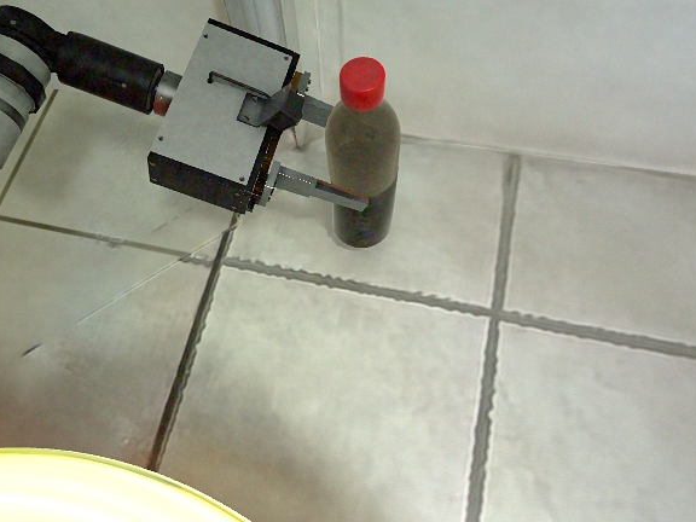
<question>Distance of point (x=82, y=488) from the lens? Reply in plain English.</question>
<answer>I'd say 135 millimetres.</answer>
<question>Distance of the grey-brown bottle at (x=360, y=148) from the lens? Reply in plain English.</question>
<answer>I'd say 401 millimetres.</answer>
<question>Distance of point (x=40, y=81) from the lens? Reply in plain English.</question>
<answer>I'd say 403 millimetres.</answer>
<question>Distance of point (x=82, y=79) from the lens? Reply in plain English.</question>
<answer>I'd say 410 millimetres.</answer>
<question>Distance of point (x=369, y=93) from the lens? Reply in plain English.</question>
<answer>I'd say 361 millimetres.</answer>
